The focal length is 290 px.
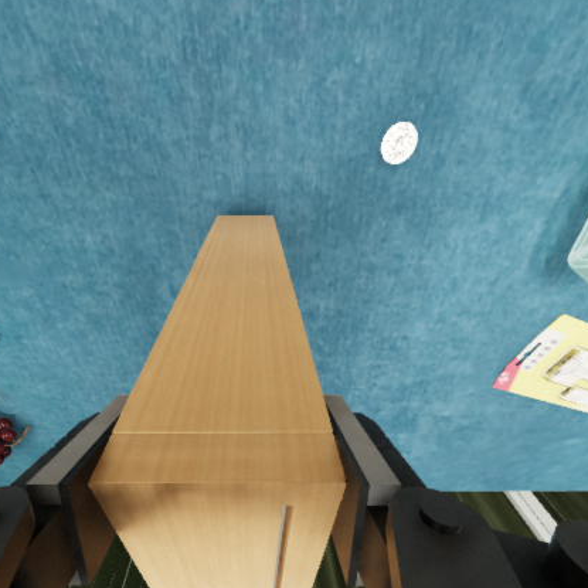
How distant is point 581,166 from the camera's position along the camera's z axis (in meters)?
0.295

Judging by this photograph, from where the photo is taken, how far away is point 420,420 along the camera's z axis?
0.394 m

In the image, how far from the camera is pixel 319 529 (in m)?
0.053

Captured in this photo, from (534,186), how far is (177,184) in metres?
0.289

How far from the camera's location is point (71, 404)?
1.028ft

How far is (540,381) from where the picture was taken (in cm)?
38.5

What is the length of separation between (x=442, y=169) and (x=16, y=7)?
0.308 metres

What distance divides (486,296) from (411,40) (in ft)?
0.725

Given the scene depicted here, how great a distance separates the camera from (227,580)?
2.40 inches

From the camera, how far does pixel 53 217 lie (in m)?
0.242

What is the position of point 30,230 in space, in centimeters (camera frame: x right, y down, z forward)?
(-23.4, -4.9, 24.2)

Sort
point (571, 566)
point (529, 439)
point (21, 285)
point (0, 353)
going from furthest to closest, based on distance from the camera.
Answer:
point (529, 439)
point (0, 353)
point (21, 285)
point (571, 566)

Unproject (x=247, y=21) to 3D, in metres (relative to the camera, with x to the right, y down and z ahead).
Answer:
(-0.036, -0.161, 0.227)

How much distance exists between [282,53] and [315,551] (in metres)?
0.275

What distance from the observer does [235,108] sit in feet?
0.789

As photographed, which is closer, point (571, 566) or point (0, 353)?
point (571, 566)

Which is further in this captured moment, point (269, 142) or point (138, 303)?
point (138, 303)
